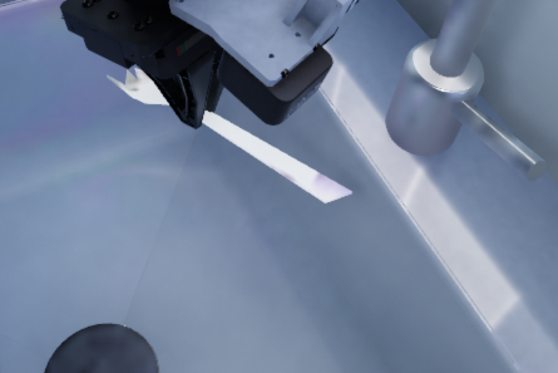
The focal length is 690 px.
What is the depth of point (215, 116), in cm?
42.4
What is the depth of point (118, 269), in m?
0.53
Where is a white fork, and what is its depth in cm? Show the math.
Pixel: (268, 156)
Endpoints: (203, 120), (340, 198)
Apparent size = sqrt((340 - 203)**2 + (198 - 120)**2) = 158 px
True size ~ 9.8 cm
Depth = focal length * true size / apparent size = 690 * 9.8 / 158 = 42.8 cm
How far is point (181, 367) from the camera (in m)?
0.49
